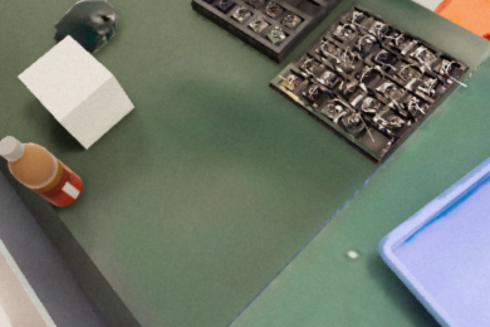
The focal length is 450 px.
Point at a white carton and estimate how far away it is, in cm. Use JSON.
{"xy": [73, 91], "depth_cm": 79.8}
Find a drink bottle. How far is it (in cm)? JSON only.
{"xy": [45, 181], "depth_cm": 72.8}
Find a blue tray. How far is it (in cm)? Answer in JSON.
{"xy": [485, 223], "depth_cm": 66.6}
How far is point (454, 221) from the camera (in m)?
0.675
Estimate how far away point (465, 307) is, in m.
0.623
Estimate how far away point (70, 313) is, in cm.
122.7
